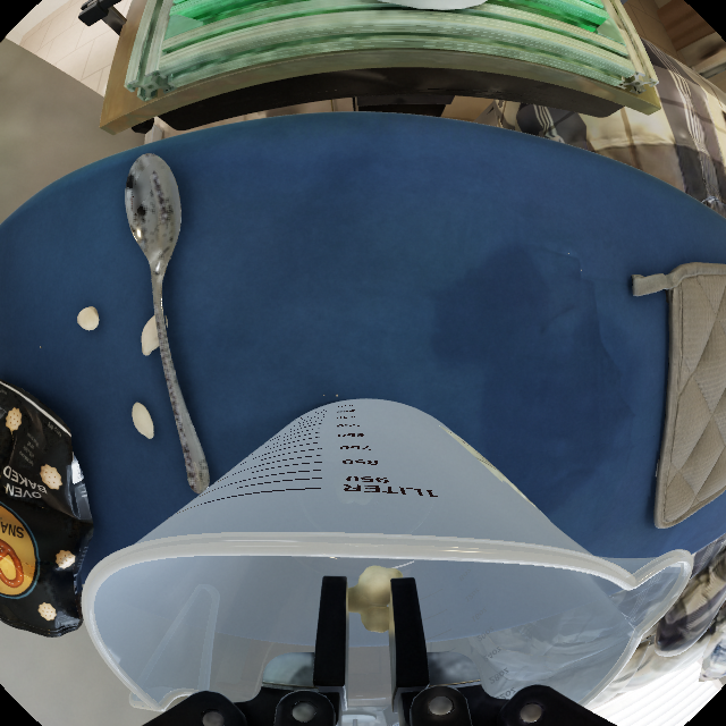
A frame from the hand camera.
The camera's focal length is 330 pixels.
(1) Depth reading at the silver spoon @ (146, 225)? (in metres)
Solution: 0.134
(2) How far are the silver spoon @ (146, 225) and the spot at (169, 57) from each other? (in metres)
Solution: 0.184
(3) Order the spot at (665, 224) and the spot at (455, 36) by distance to the camera: which is closest?
Solution: spot at (665, 224)
(4) distance the spot at (372, 262) and the spot at (455, 36)
(in metres)
Solution: 0.242
(5) Let me know the depth of the spot at (505, 277). (in metres)
Solution: 0.144
(6) What's the distance between the spot at (112, 276) and the spot at (505, 277)? (in metres)
Solution: 0.202
(7) Find out if the spot at (236, 190) is farther than 0.06 metres from the camera
Solution: yes
(8) What's the distance to the spot at (372, 262) from the camera position? (in metres)
Solution: 0.143
